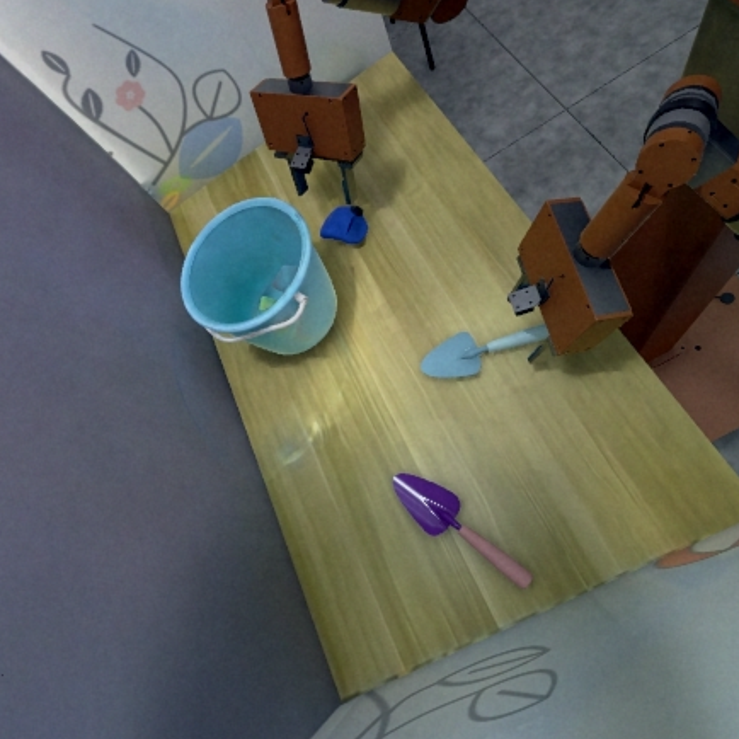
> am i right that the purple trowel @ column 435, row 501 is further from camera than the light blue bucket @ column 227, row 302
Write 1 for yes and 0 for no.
0
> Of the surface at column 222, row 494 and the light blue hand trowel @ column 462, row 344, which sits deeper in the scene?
It's the light blue hand trowel @ column 462, row 344.
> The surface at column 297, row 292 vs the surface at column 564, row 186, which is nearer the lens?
The surface at column 297, row 292 is in front.
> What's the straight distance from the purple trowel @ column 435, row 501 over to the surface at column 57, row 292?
Approximately 21.5 in.
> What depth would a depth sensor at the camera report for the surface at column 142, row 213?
About 35.0 in.
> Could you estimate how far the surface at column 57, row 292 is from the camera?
That's 21.2 in.
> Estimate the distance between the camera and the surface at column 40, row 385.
17.4 in.
